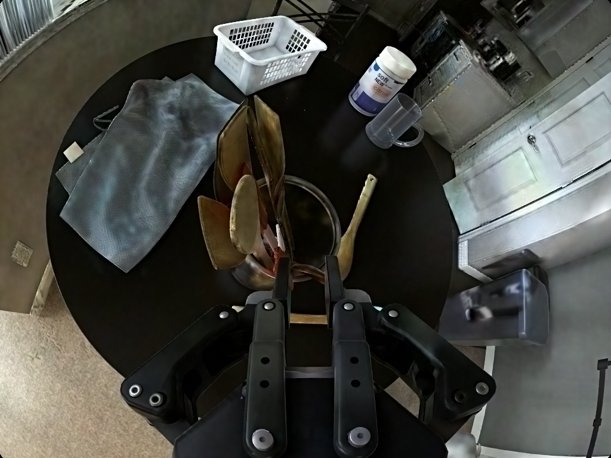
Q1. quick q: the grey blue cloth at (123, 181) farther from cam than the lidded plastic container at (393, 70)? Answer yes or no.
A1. No.

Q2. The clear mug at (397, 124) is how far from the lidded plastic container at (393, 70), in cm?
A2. 15.0 cm.

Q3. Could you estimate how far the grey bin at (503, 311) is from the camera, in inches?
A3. 43.3 in.

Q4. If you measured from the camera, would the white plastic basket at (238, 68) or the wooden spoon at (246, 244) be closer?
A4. The wooden spoon.

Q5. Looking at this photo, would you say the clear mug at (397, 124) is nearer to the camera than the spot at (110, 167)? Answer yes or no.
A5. No.

